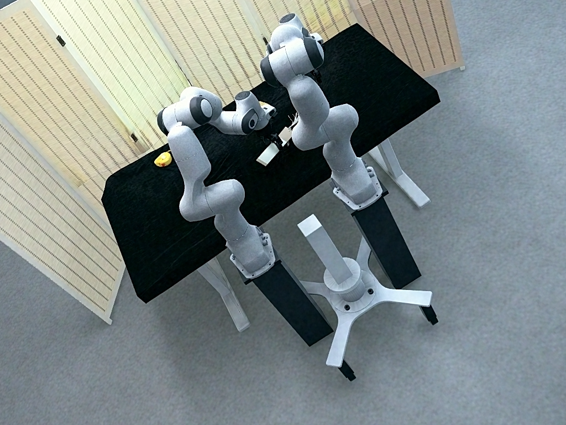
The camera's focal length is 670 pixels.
Query: Is the surface at <232, 290> or is the surface at <303, 194> the farther one from the camera?
Result: the surface at <232, 290>
Query: Is the surface at <69, 201> or is the surface at <258, 242> the farther one from the camera?
Result: the surface at <69, 201>
Query: Is the surface at <143, 208> or is the surface at <389, 46> the farther one from the camera?
Result: the surface at <389, 46>
Query: How far back from the lens is the surface at <185, 58> (feet)?
Result: The surface at <185, 58> sits about 11.7 ft away.
Query: How far is the surface at <143, 208> away from the surface at <232, 290> (feet)?
Result: Roughly 2.4 ft.
